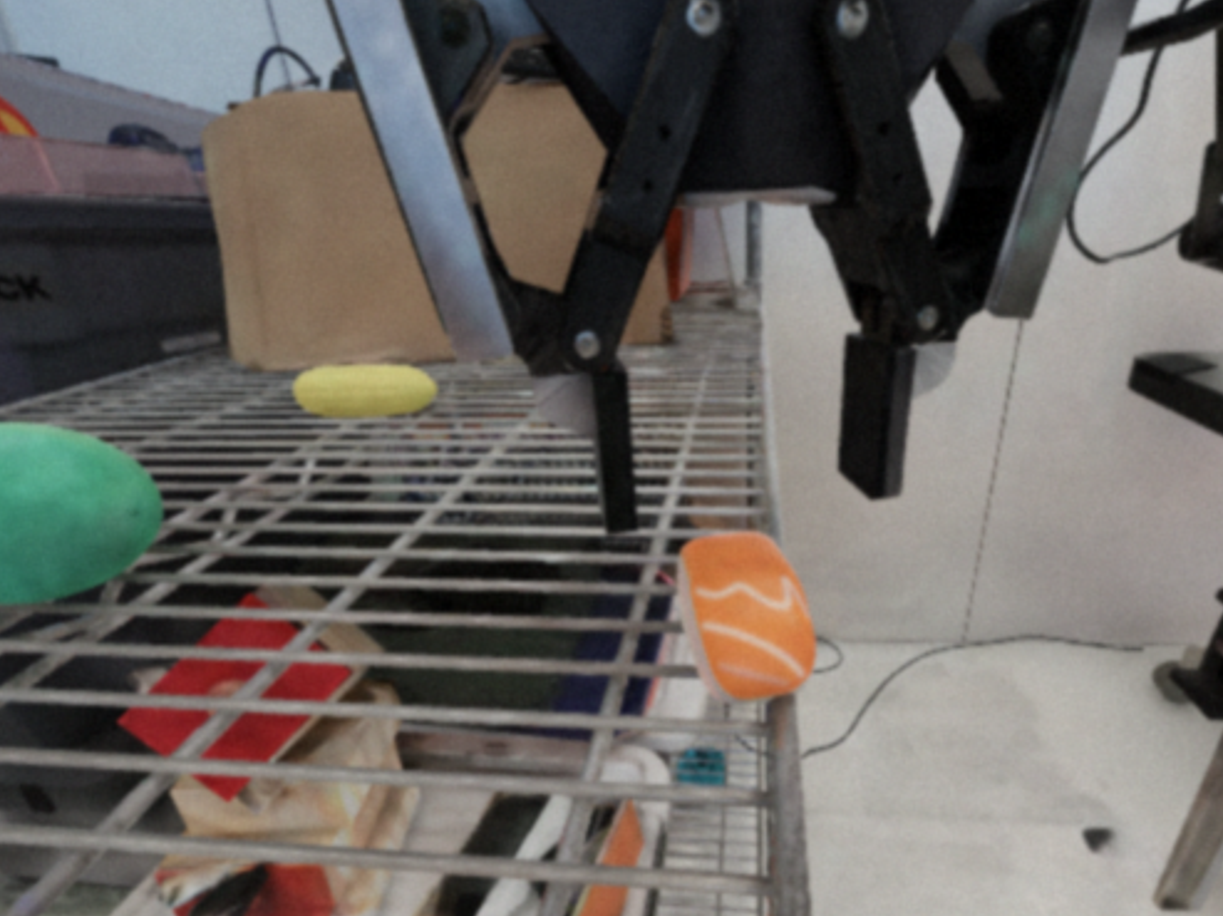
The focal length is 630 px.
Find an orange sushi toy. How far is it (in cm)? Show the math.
Pixel: (738, 609)
Opposite edges: (724, 533), (766, 701)
Apparent span = sqrt((766 - 724)^2 + (701 - 533)^2) = 173 px
Physical span ≈ 4.6 cm
Distance from the camera = focal length * physical span / apparent span = 630 * 4.6 / 173 = 16.8 cm
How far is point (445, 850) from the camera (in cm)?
59.1
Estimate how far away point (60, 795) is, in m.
0.730
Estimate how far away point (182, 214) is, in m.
0.713
